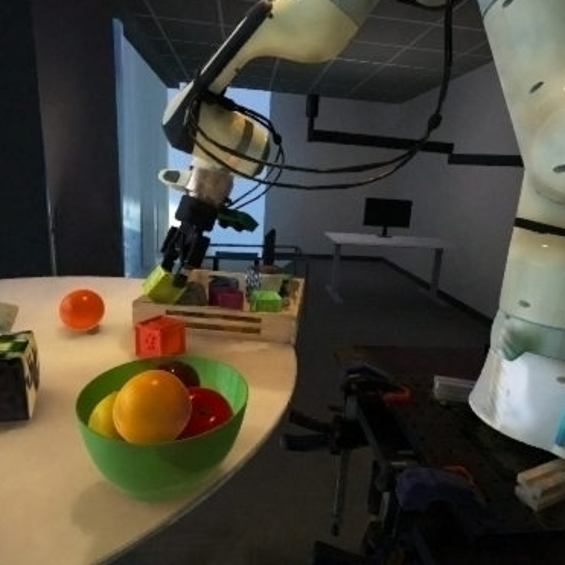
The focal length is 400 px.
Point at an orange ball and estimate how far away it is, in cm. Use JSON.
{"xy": [75, 314], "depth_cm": 67.0}
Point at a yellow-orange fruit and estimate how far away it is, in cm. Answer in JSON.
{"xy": [162, 408], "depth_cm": 29.8}
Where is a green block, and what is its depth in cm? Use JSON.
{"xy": [156, 287], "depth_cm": 71.8}
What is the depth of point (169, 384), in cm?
31.2
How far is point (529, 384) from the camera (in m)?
0.47
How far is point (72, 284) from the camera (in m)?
0.98
